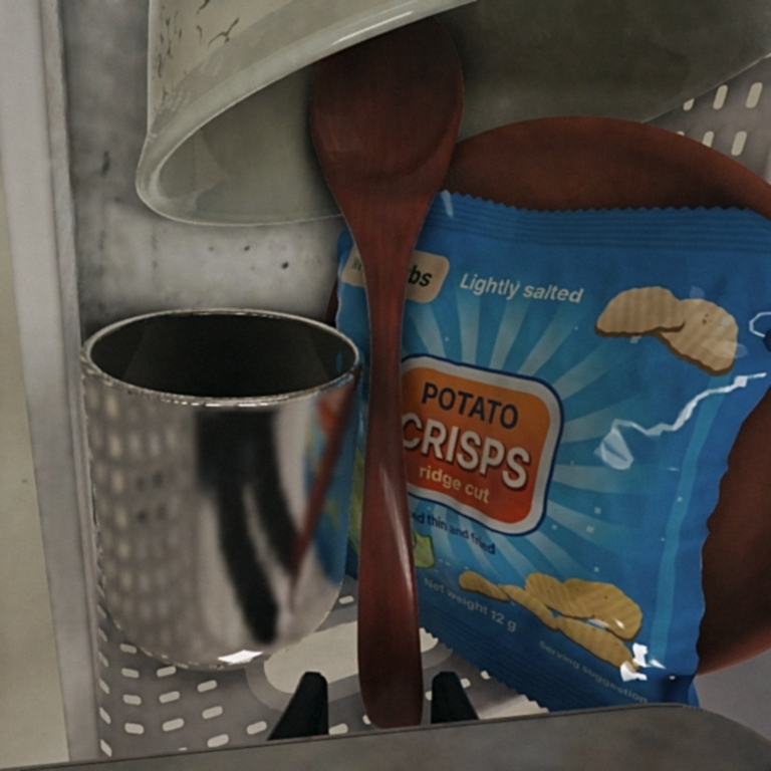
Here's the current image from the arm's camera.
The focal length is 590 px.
- sideways alignment to the brown wooden spoon near (356, 109): Left 0.6 cm
- the surface at (675, 14) lateral side vs the fingertips: Right
- the surface at (308, 599) offset from gripper (L/R): Left 1.8 cm
- jaw tips to the brown wooden spoon near (356, 109) forward along the gripper's axis: 4.9 cm
